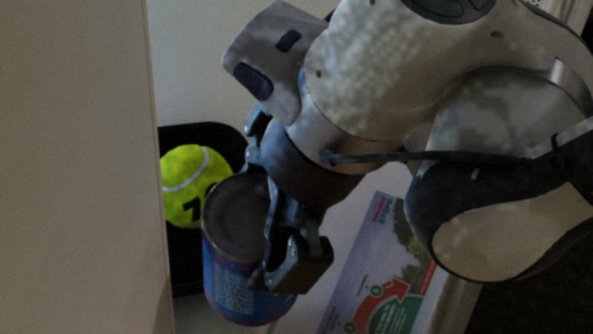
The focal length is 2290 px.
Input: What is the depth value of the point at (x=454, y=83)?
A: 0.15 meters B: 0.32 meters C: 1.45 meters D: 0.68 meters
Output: C
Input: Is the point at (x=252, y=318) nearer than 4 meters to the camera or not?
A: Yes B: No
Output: A
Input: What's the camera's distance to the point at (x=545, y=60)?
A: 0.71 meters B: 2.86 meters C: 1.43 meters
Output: C
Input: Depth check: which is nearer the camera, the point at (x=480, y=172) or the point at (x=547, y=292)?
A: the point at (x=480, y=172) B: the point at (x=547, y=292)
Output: A
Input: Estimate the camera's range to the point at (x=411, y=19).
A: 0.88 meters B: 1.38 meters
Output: B
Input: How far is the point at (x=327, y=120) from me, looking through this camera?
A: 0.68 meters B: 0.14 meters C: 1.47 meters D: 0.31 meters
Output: C
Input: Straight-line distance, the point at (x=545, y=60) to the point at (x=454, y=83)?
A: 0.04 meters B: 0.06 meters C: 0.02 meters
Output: B
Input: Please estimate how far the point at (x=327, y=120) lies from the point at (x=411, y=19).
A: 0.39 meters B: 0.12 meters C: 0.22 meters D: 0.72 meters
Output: B
